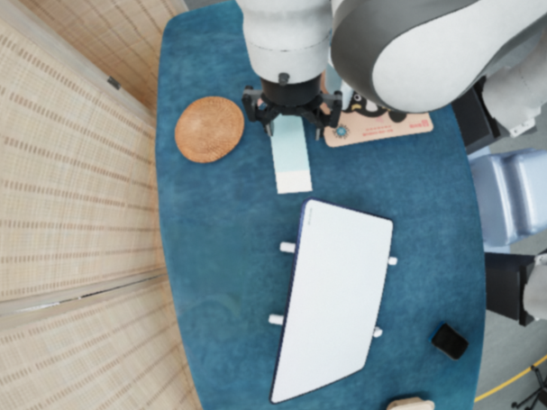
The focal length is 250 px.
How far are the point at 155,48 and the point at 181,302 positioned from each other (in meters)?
0.803

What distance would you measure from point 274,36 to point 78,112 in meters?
0.405

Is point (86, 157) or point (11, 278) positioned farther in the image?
point (86, 157)

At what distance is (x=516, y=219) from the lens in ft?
1.421

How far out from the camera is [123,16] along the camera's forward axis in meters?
0.499

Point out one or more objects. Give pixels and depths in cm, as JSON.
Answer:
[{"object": "white whiteboard", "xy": [320, 287], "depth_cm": 31.6}, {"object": "brown woven round coaster", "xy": [211, 142], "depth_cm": 48.6}, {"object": "black whiteboard eraser", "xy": [443, 340], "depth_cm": 37.9}]

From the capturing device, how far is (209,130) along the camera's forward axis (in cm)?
48.9

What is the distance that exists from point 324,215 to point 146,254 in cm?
62.5

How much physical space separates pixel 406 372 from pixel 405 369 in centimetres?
1.3

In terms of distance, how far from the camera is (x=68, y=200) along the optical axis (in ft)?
1.243

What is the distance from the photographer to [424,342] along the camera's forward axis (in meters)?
0.407

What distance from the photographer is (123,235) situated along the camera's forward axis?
579 millimetres

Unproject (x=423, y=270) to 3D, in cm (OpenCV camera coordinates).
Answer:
(30.2, 13.2, 42.7)

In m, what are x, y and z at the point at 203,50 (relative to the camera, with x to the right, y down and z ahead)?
(-0.176, -0.387, 0.525)

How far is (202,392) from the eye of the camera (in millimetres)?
436

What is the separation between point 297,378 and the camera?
0.979ft

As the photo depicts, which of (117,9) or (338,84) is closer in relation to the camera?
(338,84)

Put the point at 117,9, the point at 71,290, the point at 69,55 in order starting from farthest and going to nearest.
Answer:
the point at 117,9
the point at 71,290
the point at 69,55
